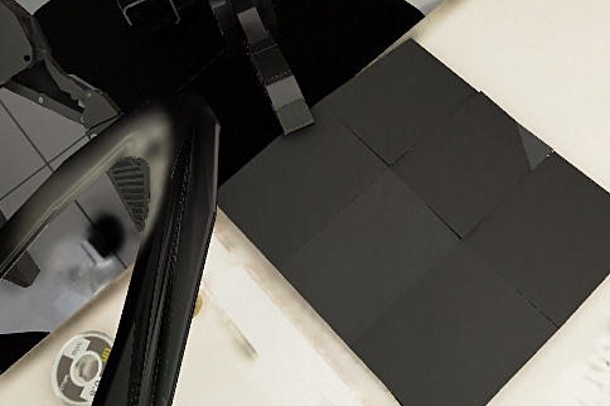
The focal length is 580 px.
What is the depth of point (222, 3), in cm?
52.9
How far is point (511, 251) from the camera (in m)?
0.460
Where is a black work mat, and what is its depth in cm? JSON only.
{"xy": [387, 260], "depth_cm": 46.4}
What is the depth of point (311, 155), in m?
0.495
